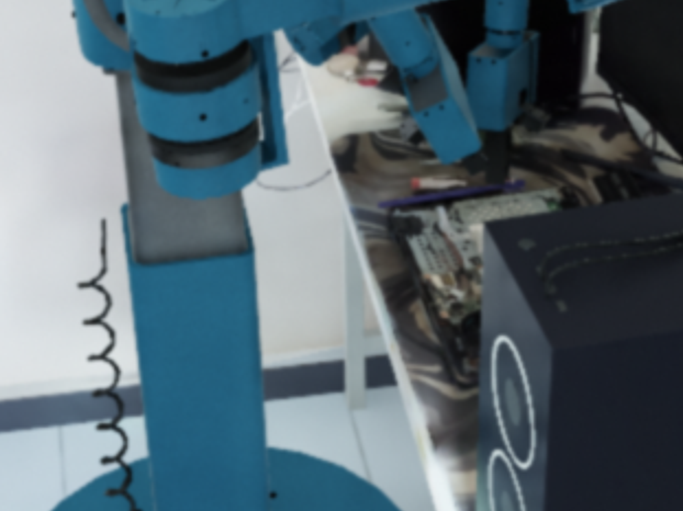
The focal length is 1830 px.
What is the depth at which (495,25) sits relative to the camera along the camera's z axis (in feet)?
6.781

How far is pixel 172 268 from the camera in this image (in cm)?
202.3

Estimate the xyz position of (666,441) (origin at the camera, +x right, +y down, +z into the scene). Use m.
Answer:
(0.259, 0.149, 1.477)

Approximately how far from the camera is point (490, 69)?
203.5 cm

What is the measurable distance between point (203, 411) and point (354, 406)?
99.1cm

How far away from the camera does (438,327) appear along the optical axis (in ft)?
6.639

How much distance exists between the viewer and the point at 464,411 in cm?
192.8

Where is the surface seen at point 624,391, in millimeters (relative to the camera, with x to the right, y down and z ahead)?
(220, 106, 1436)

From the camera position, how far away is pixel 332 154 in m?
2.360

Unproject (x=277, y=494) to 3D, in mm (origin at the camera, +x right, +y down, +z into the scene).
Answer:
(-88, 331, 2535)

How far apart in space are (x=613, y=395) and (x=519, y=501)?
6.79 inches

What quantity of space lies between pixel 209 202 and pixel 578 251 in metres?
0.597

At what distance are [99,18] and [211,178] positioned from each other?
0.273m

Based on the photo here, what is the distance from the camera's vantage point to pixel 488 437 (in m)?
1.636

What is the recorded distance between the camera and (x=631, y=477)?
4.888 ft

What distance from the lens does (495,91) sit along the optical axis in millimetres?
2041
